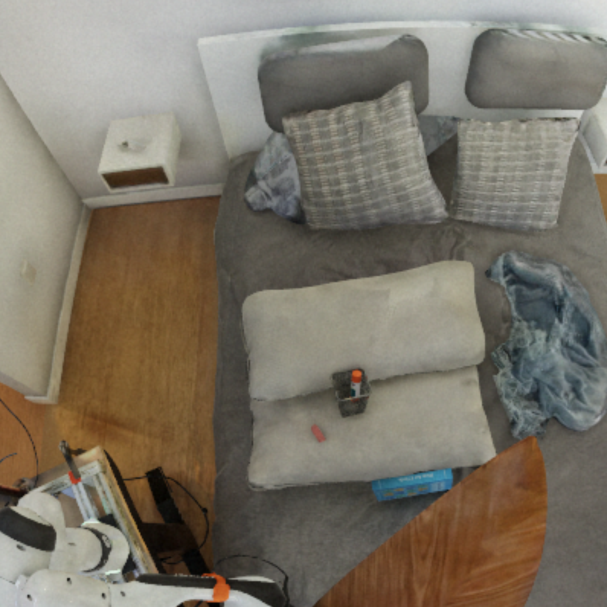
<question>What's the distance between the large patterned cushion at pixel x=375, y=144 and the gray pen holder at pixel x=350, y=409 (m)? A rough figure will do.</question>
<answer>They're about 0.9 m apart.</answer>
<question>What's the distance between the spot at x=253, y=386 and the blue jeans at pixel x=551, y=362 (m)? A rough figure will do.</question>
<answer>They're about 1.0 m apart.</answer>
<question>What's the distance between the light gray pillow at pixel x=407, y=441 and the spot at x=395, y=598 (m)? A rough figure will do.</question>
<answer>They're about 0.5 m apart.</answer>
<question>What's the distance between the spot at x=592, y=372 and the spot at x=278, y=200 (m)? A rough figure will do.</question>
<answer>They're about 1.3 m apart.</answer>
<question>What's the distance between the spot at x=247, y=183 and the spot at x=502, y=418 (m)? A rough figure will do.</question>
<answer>They're about 1.3 m apart.</answer>
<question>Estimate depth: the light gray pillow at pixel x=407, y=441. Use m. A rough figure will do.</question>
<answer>It's about 1.4 m away.</answer>
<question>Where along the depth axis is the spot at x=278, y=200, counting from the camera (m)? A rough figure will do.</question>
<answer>The camera is 1.9 m from the spot at x=278, y=200.</answer>
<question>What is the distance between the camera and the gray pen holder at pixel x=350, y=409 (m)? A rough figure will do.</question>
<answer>1.4 m, roughly.</answer>
